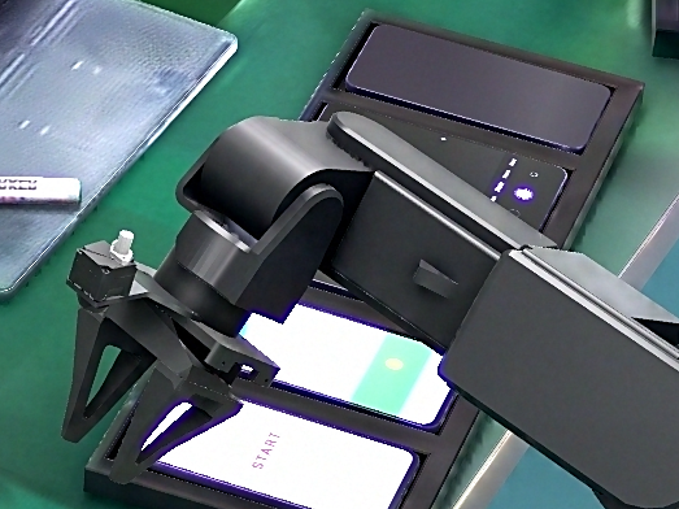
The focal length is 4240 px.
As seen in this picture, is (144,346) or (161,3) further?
(161,3)

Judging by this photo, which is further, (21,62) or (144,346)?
(21,62)

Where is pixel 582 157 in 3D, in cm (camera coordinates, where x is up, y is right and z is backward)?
(6.2, 15.5, -271.7)

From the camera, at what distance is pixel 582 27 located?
286.2 cm

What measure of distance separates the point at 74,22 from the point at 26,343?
1.064 feet

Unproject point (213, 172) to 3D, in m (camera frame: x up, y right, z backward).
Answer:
(0.045, -0.068, -2.308)

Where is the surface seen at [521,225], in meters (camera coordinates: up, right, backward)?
(0.016, 0.099, -2.316)

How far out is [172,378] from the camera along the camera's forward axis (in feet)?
7.489

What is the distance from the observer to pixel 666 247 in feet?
8.974

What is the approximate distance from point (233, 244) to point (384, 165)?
0.326 feet

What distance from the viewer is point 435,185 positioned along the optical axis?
2.312 metres

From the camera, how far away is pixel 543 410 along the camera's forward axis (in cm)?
222.6

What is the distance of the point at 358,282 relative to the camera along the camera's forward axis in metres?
2.325

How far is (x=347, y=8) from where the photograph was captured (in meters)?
2.858

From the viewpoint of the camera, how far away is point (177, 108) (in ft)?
9.000

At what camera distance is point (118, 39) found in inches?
110.15

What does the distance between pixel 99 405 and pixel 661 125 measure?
1.895 ft

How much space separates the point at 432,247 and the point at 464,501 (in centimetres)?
23.8

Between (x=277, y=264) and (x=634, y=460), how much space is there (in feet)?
0.758

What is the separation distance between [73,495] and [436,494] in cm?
21.1
